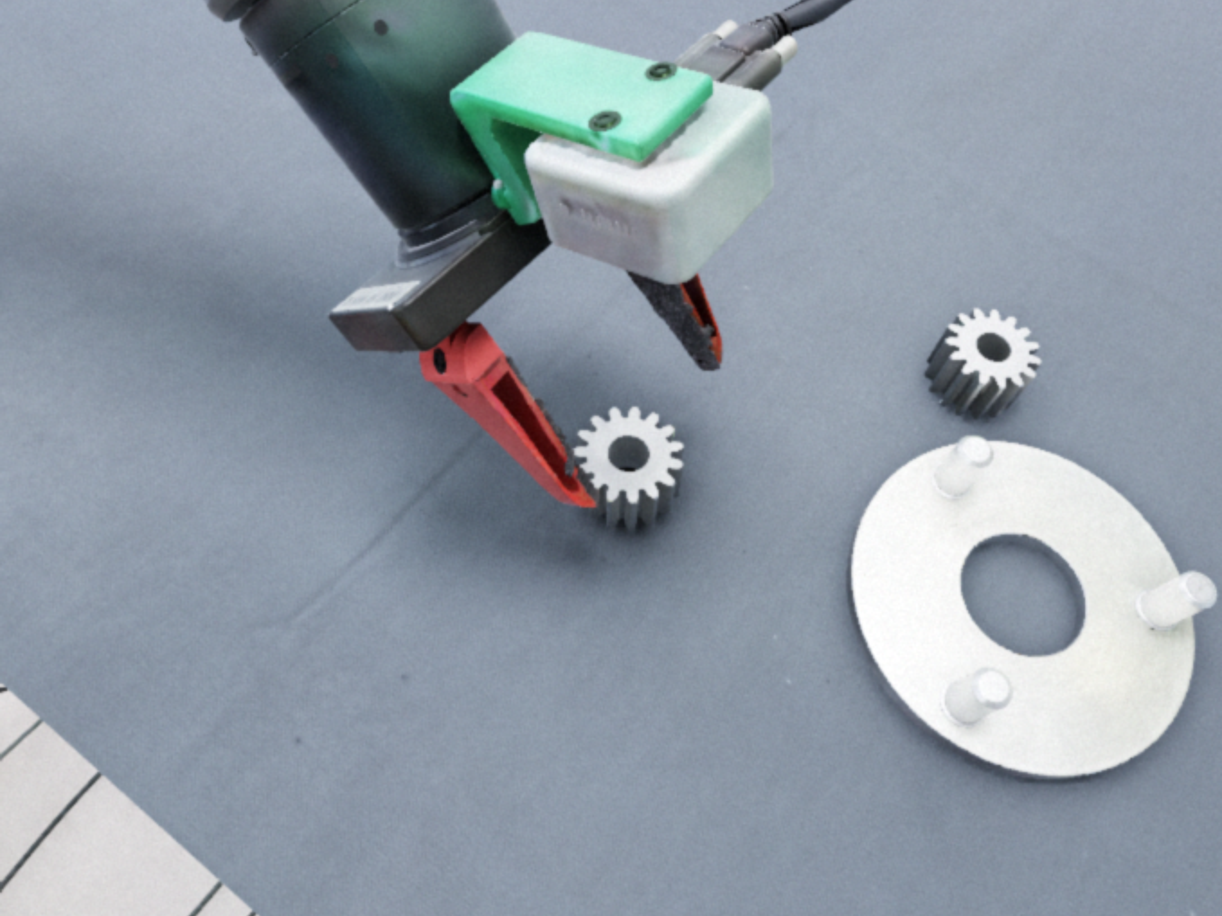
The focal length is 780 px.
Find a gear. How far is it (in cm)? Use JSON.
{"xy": [972, 355], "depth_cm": 33.3}
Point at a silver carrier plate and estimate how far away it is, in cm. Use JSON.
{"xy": [891, 585], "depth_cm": 30.3}
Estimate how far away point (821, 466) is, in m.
0.33
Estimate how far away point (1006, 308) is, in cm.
38.0
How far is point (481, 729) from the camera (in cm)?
27.3
